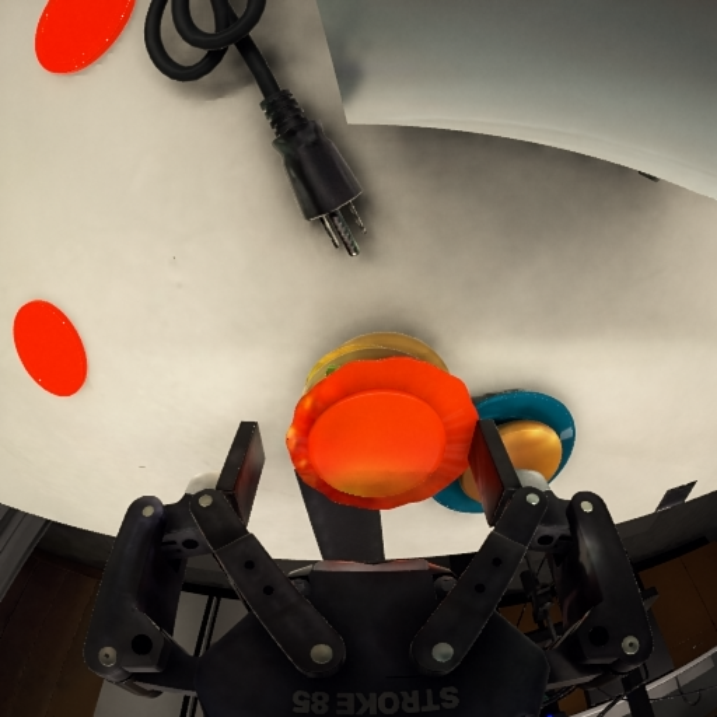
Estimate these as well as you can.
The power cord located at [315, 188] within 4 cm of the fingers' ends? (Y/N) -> N
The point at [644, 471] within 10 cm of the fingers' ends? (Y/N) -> N
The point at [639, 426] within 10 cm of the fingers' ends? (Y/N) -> N
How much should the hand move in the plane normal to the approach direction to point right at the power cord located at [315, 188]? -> 1.9 cm left and 9.3 cm up
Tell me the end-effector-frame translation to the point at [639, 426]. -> 19.6 cm right, 4.4 cm down and 3.5 cm forward
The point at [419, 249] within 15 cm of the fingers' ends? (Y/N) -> Y
